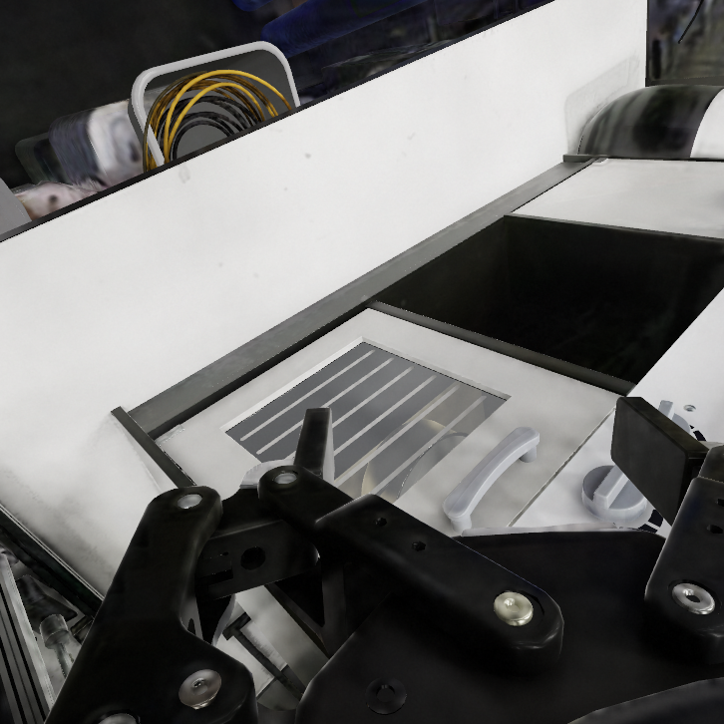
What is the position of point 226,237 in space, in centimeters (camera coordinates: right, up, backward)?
(-15.3, 14.2, -60.9)

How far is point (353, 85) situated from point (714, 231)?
1.587ft

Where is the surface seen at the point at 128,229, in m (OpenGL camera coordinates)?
(-0.233, 0.132, -0.541)

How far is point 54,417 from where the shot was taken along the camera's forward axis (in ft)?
1.80

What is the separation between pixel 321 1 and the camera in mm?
1132

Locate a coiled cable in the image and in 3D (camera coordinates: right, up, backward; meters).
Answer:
[196, 79], at (-0.223, 0.385, -0.726)

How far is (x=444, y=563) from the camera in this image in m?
0.08

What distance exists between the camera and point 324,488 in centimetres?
10.8

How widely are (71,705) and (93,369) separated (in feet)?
1.80

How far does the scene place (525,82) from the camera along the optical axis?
858 mm

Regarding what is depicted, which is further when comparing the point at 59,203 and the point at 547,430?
the point at 59,203

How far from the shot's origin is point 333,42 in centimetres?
137.4

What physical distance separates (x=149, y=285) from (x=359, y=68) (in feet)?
2.52

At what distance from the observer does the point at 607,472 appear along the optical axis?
1.145 feet

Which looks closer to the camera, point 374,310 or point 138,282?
point 138,282

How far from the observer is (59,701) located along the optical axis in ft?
0.22

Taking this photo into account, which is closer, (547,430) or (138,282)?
(547,430)

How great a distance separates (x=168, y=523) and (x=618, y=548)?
0.08 m
